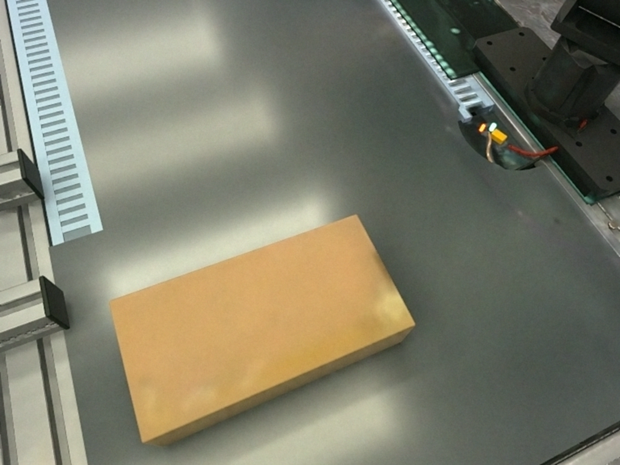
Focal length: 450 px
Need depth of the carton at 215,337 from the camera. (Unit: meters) 0.278 meters
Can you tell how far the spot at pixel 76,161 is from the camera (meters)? 0.390 meters
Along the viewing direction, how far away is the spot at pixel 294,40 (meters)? 0.474 meters
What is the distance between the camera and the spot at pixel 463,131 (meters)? 0.434 meters
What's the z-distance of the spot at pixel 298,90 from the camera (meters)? 0.441 meters
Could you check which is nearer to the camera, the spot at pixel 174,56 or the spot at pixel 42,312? the spot at pixel 42,312
